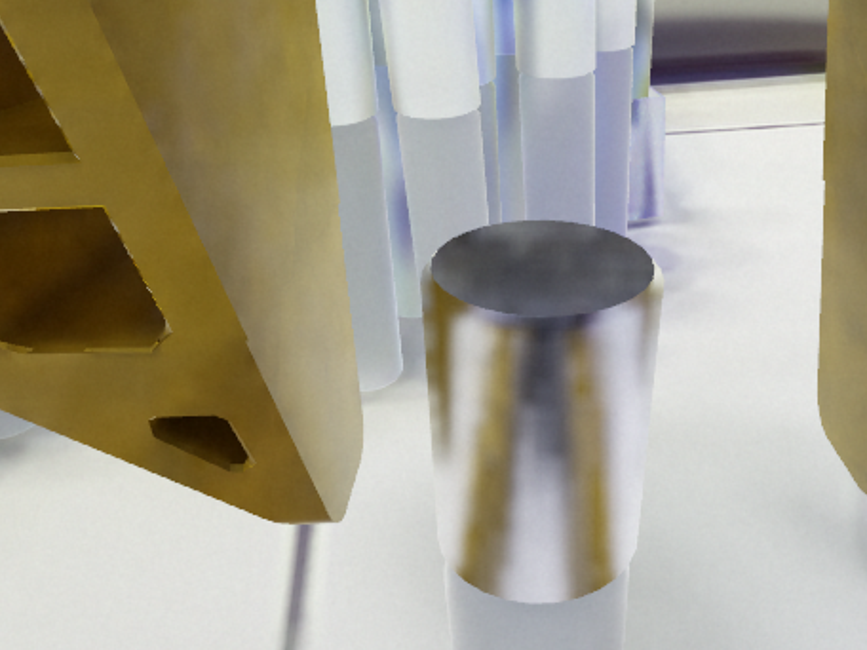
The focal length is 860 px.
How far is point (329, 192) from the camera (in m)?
0.072
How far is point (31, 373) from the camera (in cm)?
5.1
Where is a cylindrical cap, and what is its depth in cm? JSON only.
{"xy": [539, 451], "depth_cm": 5.5}
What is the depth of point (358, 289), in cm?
17.3
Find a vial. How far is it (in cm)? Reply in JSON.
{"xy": [451, 80], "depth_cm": 15.1}
